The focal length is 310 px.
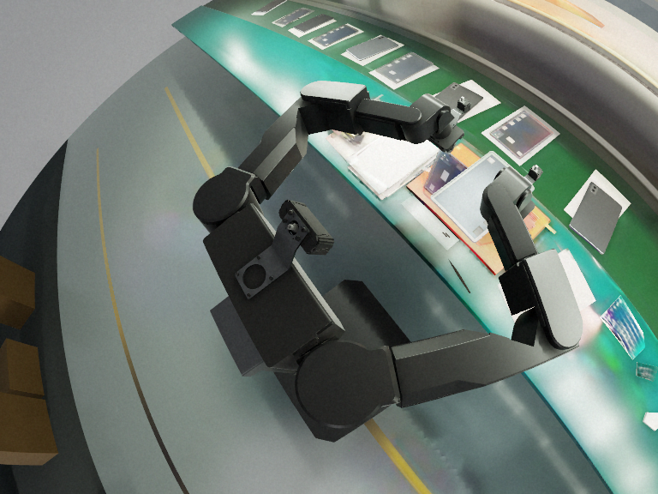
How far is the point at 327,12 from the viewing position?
1.823 m

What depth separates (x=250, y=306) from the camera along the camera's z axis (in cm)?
43.9

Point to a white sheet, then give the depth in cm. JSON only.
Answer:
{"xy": [511, 155], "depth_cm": 99.4}

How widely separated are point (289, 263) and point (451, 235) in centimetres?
65.3

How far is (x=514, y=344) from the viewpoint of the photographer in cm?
38.8

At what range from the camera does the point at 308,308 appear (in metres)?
0.417

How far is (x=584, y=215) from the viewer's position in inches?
32.26

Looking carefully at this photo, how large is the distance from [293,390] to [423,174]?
3.559 ft

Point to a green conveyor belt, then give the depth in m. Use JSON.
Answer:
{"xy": [637, 254], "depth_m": 0.711}

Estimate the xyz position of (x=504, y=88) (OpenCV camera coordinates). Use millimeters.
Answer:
(814, -734, 1139)

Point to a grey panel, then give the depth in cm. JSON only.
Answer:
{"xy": [596, 212], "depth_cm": 80.9}

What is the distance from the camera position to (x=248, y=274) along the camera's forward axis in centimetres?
46.3

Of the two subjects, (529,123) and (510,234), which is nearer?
(510,234)

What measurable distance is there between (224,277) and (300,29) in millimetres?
2012

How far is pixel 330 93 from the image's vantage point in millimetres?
652

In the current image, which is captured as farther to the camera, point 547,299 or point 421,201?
point 421,201

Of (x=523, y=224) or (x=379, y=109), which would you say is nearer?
(x=523, y=224)

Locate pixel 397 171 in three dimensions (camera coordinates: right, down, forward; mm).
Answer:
(240, -264, 1044)

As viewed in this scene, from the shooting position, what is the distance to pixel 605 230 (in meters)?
0.776

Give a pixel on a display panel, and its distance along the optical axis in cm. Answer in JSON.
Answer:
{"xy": [517, 132], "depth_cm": 102.4}

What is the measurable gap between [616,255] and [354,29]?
1.840 meters
